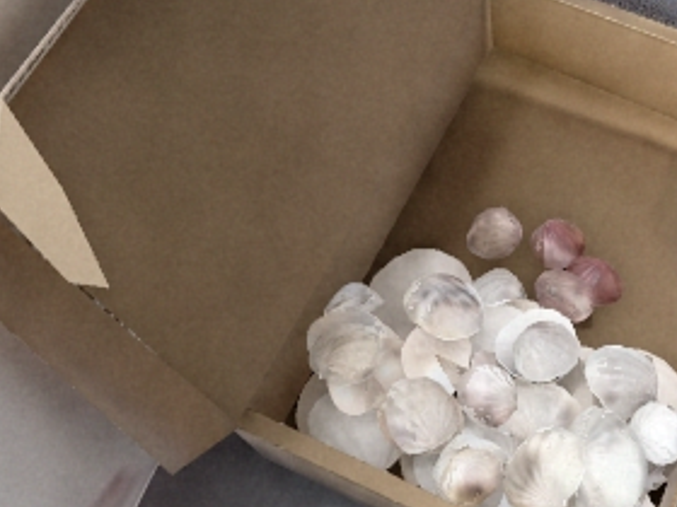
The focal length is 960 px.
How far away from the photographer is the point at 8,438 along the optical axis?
0.777ft

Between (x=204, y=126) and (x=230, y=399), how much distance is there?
3.12 inches

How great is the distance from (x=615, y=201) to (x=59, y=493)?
19.7cm

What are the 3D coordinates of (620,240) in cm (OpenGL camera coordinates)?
(9.7, 0.5, -32.2)

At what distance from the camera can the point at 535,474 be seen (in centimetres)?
24.7

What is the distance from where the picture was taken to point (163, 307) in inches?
9.04

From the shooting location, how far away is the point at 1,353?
22.4cm

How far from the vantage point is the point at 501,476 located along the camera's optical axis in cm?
25.9

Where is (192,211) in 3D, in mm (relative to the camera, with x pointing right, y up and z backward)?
(-32, 10, -228)

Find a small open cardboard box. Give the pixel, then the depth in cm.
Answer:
[298,121], 25.4 cm

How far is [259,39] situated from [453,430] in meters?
0.118

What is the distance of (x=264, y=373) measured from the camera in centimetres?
27.5

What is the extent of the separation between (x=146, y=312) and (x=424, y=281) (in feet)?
0.300

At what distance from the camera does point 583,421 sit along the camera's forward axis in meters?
0.258

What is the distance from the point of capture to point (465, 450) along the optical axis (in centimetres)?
26.3
